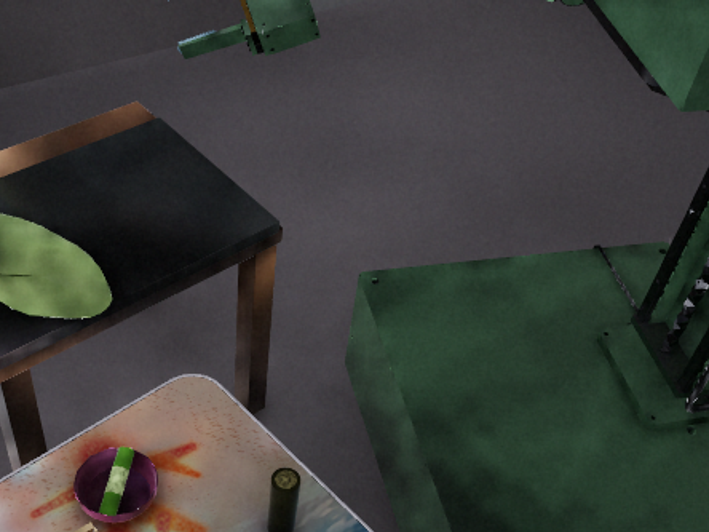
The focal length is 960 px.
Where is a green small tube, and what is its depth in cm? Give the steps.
Position in the image: (118, 468)
Endpoints: (107, 514), (127, 447)
Span in the image = sqrt((127 - 107)^2 + (514 - 447)^2) = 70 px
Actual span: about 6.3 cm
Distance = focal length * actual span / span in the image = 960 * 6.3 / 70 = 86.4 cm
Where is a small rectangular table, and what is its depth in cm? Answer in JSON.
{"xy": [107, 187], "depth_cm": 119.9}
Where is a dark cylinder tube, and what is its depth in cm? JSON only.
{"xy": [285, 483], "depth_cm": 79.7}
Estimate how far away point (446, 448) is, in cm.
118.6
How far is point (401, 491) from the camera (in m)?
1.28
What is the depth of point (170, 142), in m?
1.27
